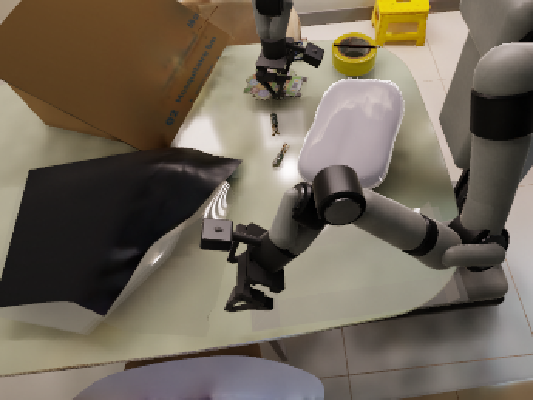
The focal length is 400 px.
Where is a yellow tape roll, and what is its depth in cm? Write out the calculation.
Pixel: (357, 64)
Edges: (332, 54), (376, 54)
Span in pixels = 376 - 332 = 44 px
True span ≈ 11.4 cm
Distance = focal length × true span / span in pixels = 400 × 11.4 / 44 = 103.6 cm
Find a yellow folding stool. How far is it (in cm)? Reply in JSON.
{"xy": [387, 14], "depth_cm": 201.4}
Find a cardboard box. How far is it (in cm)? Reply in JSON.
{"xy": [81, 57], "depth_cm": 88.2}
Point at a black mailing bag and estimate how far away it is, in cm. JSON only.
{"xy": [99, 223], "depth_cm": 78.7}
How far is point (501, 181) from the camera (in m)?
0.573
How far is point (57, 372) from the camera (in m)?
1.426
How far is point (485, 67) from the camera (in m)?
0.510
